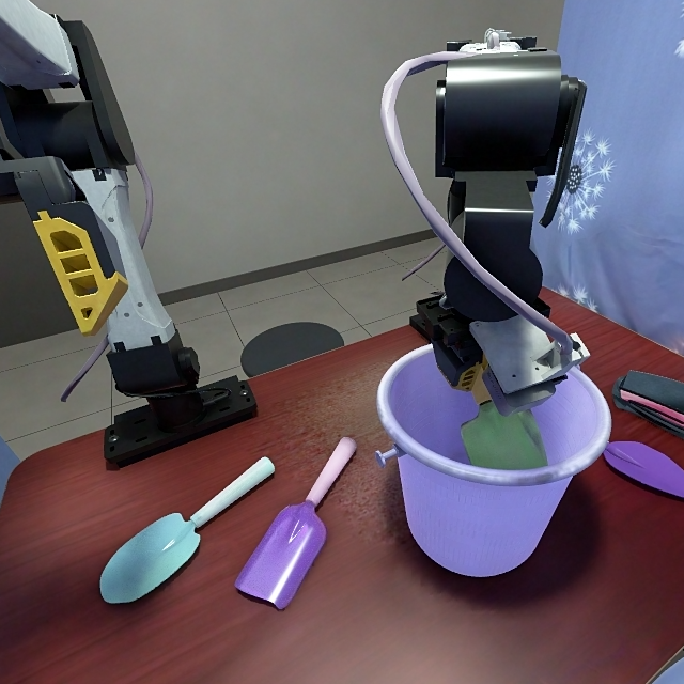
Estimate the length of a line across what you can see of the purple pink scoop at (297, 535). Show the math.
Actual size ≈ 20.0 cm
Endpoints: (259, 597), (355, 443)
Size in pixels = √((355 − 259)² + (597 − 443)²) = 181 px
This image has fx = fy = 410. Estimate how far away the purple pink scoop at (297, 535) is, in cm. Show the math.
Distance from the camera = focal length × actual size ÷ size in pixels = 410 × 20.0 ÷ 181 = 45.3 cm
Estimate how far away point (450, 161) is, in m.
0.287
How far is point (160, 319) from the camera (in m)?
0.490
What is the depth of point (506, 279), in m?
0.236
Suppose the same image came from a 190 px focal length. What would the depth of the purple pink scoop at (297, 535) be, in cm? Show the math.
Distance from the camera = focal length × actual size ÷ size in pixels = 190 × 20.0 ÷ 181 = 21.0 cm
